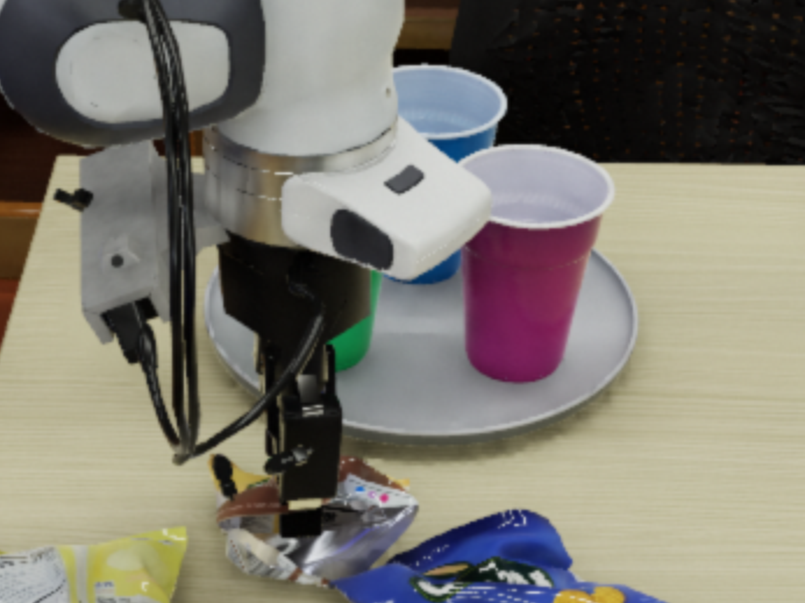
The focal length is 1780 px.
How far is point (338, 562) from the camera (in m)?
0.911
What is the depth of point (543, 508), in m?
0.967
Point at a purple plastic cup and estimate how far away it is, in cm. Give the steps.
Position in the image: (547, 217)
Edge pixels: (535, 144), (540, 379)
Apparent size = sqrt((540 - 535)**2 + (379 - 144)**2) = 235 px
True size ~ 13.7 cm
Distance from the camera = focal length * true size / apparent size = 1780 * 13.7 / 235 = 103.8 cm
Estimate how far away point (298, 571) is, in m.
0.917
